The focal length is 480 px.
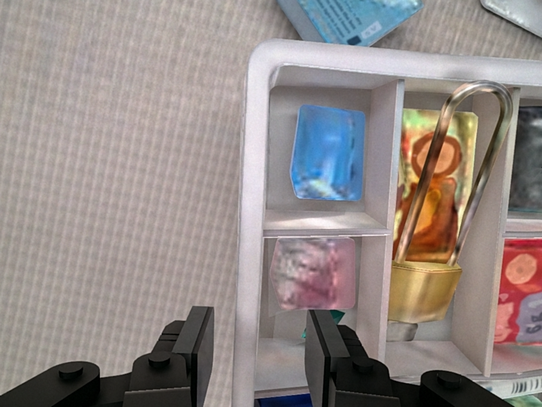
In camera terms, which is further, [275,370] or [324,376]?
[275,370]

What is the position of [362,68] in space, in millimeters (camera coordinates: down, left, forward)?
(-45, -30, 159)

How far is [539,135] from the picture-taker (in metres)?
0.196

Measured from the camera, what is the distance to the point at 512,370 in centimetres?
19.7

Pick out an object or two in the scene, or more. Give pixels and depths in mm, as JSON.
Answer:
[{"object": "brass padlock", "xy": [406, 305], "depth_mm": 205}]

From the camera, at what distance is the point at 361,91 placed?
0.677 feet

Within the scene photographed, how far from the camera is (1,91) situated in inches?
14.98

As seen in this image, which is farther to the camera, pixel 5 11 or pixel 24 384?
pixel 5 11

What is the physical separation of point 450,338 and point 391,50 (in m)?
0.139

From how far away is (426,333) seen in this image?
0.225 metres

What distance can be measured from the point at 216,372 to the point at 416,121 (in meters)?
0.315

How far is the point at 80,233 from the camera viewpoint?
0.400 m

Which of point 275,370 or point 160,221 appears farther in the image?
point 160,221

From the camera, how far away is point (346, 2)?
1.061ft

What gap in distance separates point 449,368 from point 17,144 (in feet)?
1.167

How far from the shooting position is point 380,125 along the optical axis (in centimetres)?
19.1

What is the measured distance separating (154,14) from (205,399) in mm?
328

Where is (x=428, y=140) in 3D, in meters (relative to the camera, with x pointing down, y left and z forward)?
(-0.025, -0.062, 0.187)
